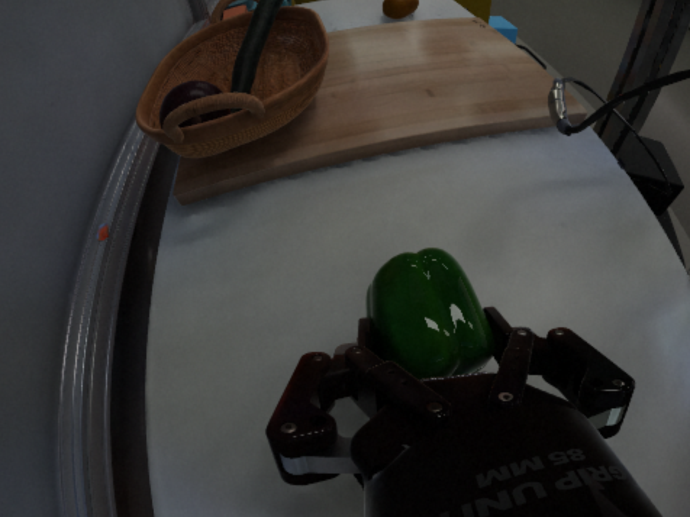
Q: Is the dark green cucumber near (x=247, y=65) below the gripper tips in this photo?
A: No
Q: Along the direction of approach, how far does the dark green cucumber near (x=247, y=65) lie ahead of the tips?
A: 255 millimetres
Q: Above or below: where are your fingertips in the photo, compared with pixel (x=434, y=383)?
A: Above
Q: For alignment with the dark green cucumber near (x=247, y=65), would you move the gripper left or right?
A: Left
